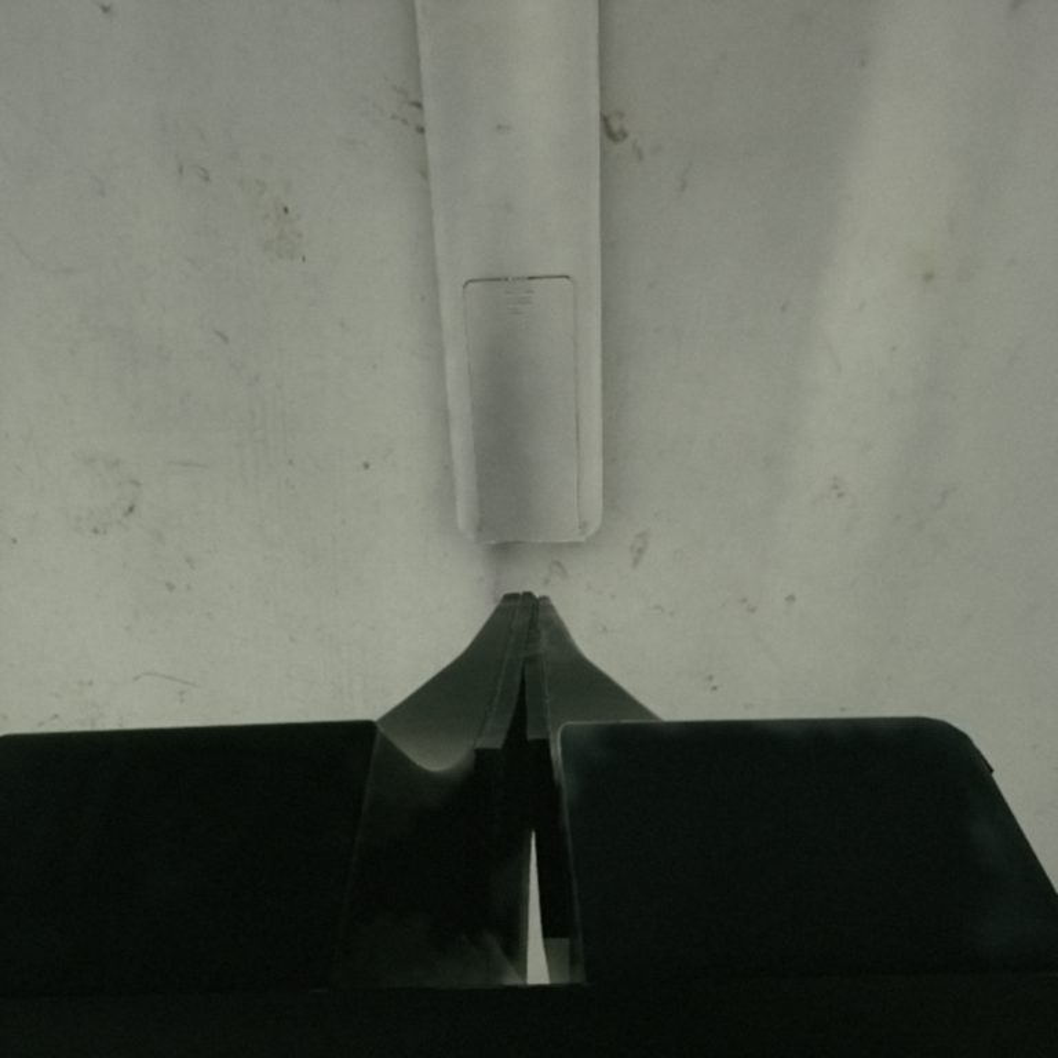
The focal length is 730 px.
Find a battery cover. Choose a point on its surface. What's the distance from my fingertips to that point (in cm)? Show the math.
Where the fingertips would meet: pixel (526, 590), depth: about 14.5 cm
Battery cover: pixel (539, 459), depth: about 17.0 cm
Ahead = object depth - fingertip depth = 17.0 - 14.5 = 2.5 cm
Right of the fingertips: about 0.3 cm
Down from the fingertips: about -2.9 cm
Total distance = sqrt(ahead^2 + right^2 + down^2) = sqrt(2.5^2 + 0.3^2 + (-2.9)^2) = 3.8 cm
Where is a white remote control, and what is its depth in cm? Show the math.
Location: (522, 216)
Edge pixels: (436, 270), (600, 267)
Size in pixels = sqrt((600 - 436)^2 + (270 - 267)^2) = 164 px
Real size: about 3.5 cm
Distance from the camera = focal length * real size / size in pixels = 730 * 3.5 / 164 = 15.6 cm
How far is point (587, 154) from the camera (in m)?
0.148
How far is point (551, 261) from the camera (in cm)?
15.5
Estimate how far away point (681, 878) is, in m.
0.031
